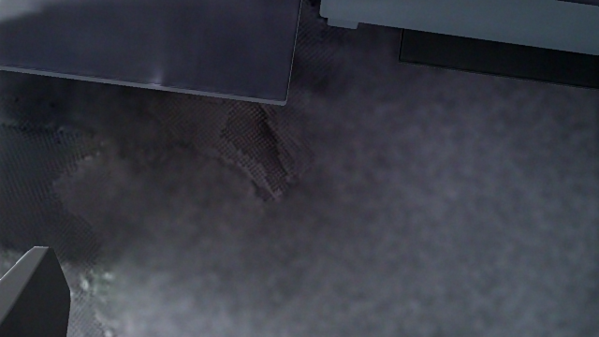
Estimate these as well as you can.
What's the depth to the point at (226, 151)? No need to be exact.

104 cm

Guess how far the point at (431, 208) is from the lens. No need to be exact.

103 cm

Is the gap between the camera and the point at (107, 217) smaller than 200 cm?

yes

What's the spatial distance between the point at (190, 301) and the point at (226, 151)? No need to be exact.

22 cm

